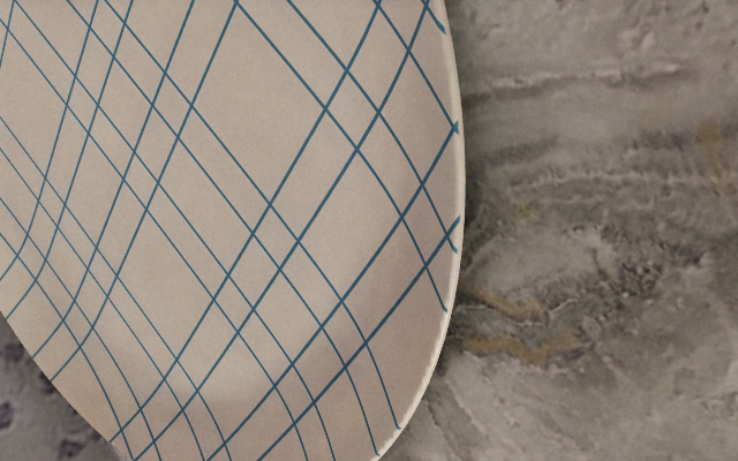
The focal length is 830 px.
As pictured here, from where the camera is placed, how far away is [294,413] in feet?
0.758

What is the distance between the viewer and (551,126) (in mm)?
158

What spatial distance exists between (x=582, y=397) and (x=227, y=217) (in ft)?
0.348

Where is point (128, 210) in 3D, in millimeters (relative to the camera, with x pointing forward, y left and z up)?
(258, 75, 6)

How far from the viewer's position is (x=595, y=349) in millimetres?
168

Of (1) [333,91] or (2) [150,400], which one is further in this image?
(2) [150,400]

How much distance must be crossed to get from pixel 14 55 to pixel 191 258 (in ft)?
0.320

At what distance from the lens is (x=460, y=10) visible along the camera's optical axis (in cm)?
16.3

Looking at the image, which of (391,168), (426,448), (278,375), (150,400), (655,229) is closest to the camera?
(655,229)

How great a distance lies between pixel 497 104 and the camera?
6.48 inches

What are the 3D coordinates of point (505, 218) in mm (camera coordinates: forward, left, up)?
(172, -28, 2)

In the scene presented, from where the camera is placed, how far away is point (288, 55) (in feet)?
0.631

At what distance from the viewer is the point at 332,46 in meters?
0.182

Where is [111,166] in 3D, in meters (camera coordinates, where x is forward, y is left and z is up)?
(0.257, 0.080, 0.020)

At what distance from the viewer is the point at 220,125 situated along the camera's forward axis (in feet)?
0.709

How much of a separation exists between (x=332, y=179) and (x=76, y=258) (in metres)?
0.135

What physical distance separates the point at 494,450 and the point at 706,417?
0.176ft

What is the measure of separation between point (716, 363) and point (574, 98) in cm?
5.5

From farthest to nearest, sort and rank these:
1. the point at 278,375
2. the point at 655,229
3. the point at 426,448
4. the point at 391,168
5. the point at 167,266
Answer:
the point at 167,266 → the point at 278,375 → the point at 426,448 → the point at 391,168 → the point at 655,229

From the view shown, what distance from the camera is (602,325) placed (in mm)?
165

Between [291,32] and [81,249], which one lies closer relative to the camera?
[291,32]

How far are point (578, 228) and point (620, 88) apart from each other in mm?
29

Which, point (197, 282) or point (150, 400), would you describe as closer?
point (197, 282)
